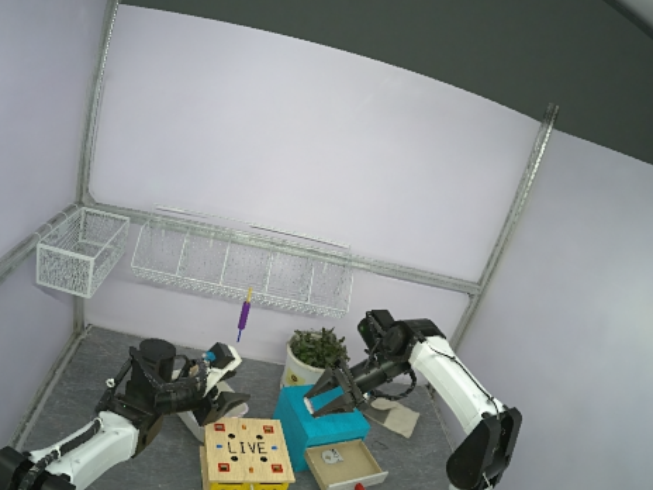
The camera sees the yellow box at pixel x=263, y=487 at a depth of 65.6cm.
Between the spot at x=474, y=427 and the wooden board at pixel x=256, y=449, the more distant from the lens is the wooden board at pixel x=256, y=449.
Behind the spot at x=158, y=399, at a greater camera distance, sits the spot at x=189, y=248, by 53.0cm.
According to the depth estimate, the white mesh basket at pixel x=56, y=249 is 76.3cm from the camera.
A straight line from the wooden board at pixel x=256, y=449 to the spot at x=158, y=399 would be 22.7cm long.
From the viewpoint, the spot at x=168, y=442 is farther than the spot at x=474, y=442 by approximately 31.6cm.
